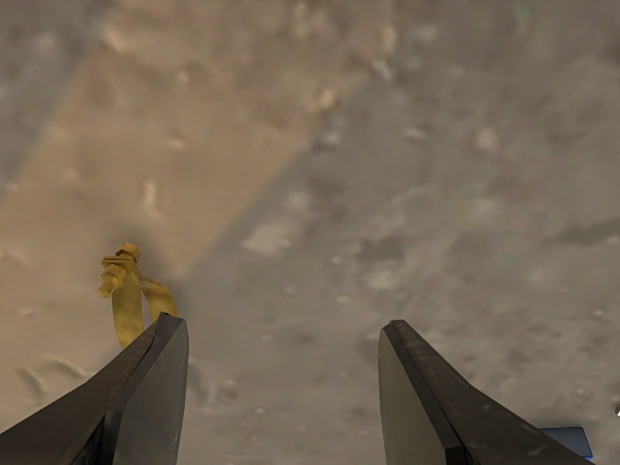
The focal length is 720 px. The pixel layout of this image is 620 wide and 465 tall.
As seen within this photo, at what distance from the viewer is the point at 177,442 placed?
5.41 inches

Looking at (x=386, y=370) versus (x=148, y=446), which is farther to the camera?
(x=386, y=370)

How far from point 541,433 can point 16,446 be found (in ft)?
0.210

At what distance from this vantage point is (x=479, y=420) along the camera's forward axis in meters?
0.095

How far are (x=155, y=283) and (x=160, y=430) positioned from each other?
16.4 cm

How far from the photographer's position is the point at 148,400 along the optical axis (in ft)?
0.356

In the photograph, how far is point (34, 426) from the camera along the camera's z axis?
0.091 metres

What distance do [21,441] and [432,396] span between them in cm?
5.5

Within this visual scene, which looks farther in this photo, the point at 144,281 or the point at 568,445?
the point at 568,445

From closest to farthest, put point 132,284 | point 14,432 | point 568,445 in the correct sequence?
point 14,432 → point 132,284 → point 568,445

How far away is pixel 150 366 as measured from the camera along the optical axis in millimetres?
110

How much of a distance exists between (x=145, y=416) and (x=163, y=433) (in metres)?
0.018

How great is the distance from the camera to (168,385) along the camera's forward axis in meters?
0.127

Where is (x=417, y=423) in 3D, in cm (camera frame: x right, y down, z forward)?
(1.6, 2.8, 10.6)

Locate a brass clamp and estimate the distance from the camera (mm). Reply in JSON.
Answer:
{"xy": [126, 277], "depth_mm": 264}

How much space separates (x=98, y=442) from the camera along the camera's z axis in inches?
3.62

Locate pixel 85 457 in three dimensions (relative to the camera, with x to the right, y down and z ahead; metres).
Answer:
(-0.027, 0.027, 0.086)

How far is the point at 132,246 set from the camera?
0.271 metres
